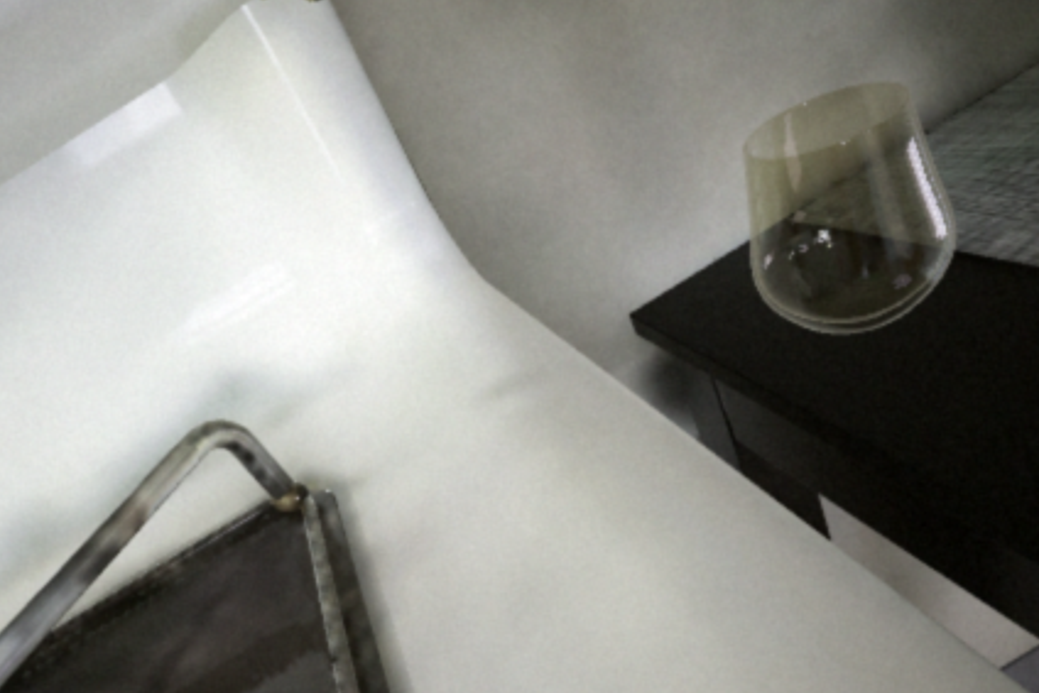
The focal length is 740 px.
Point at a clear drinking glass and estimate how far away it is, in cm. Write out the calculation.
Pixel: (851, 260)
Endpoints: (805, 100), (880, 325)
Apparent size = sqrt((880 - 805)^2 + (325 - 100)^2) = 237 px
Real size: about 12.1 cm
Depth = focal length * real size / apparent size = 740 * 12.1 / 237 = 37.8 cm
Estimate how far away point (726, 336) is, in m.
0.442
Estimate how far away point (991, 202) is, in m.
0.416
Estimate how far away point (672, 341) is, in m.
0.471
